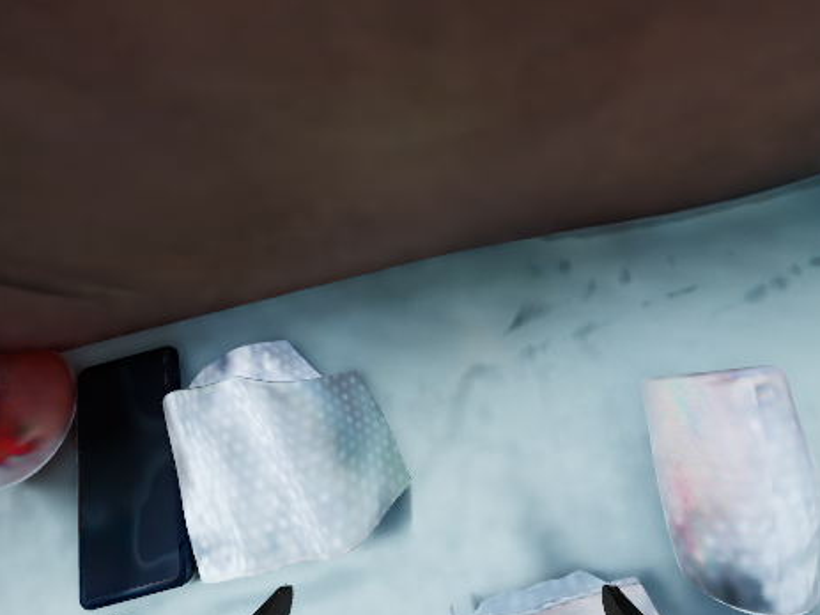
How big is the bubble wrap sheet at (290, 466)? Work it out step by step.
Physical size ≈ 14.8 cm
Opposite edges: (180, 490), (396, 443)
Size in the image = sqrt((396 - 180)^2 + (490 - 443)^2) = 221 px
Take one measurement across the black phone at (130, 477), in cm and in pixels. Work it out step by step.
Physical size ≈ 7.2 cm
Opposite edges: (78, 482), (176, 474)
Size in the image = sqrt((176 - 78)^2 + (482 - 474)^2) = 98 px
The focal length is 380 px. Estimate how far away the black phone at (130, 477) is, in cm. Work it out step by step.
Depth = focal length * physical size / size in the image = 380 * 7.2 / 98 = 27.9 cm
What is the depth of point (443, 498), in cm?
26.1
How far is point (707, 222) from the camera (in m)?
0.29
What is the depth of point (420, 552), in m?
0.26
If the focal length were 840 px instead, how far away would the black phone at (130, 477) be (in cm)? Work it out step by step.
Depth = focal length * physical size / size in the image = 840 * 7.2 / 98 = 61.7 cm
